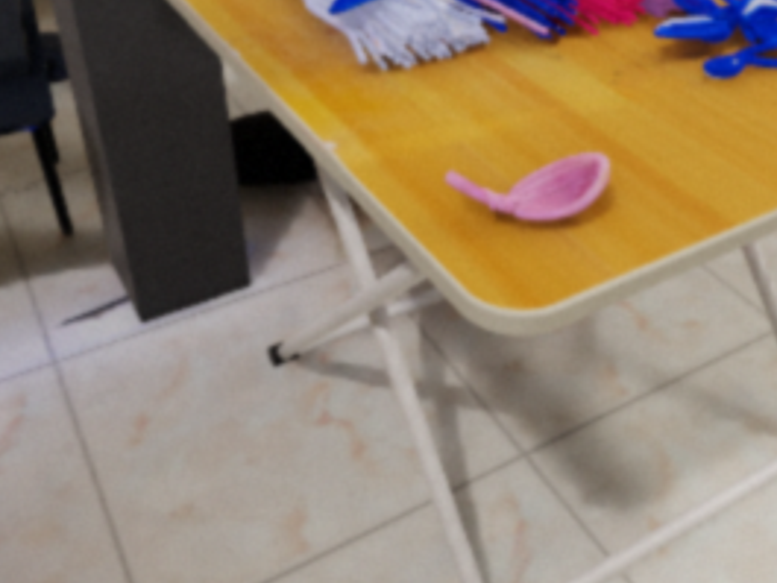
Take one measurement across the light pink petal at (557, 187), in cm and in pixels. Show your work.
Actual size ~ 8.2 cm
Edge pixels: (472, 199), (609, 180)
Apparent size = sqrt((609 - 472)**2 + (199 - 180)**2) = 138 px
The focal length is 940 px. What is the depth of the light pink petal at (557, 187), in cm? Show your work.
Depth = focal length * actual size / apparent size = 940 * 8.2 / 138 = 55.9 cm
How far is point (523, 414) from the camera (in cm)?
104.8
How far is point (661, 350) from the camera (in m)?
1.143
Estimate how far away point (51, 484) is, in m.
0.947
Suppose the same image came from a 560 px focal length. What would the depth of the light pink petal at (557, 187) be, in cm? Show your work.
Depth = focal length * actual size / apparent size = 560 * 8.2 / 138 = 33.3 cm
